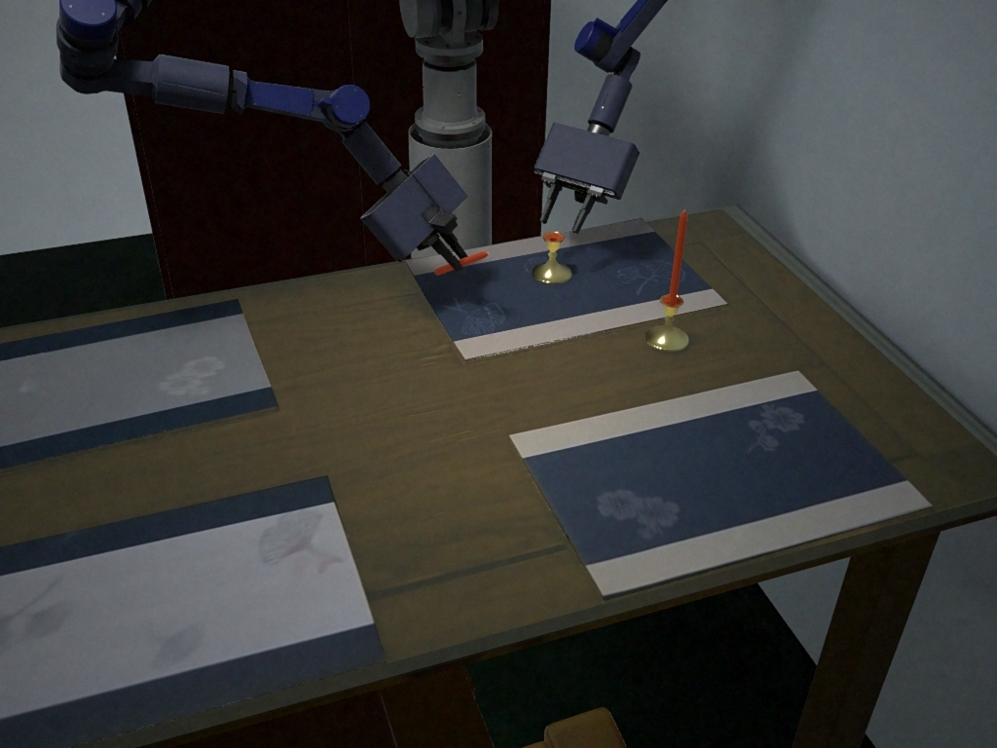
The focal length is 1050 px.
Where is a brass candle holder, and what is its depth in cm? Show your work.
Location: (551, 270)
Endpoints: (551, 231), (551, 284)
Apparent size = 284 − 231 = 53 px
Real size ≈ 8.5 cm
Depth = focal length × real size / apparent size = 1050 × 8.5 / 53 = 168.4 cm
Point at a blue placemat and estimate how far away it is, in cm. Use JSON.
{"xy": [709, 482], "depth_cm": 134.7}
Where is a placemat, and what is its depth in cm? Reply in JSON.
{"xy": [128, 398], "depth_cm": 146.8}
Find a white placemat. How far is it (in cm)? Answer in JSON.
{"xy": [154, 585], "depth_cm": 119.5}
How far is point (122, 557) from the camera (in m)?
1.229
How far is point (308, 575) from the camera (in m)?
1.212
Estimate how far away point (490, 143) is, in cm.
203.2
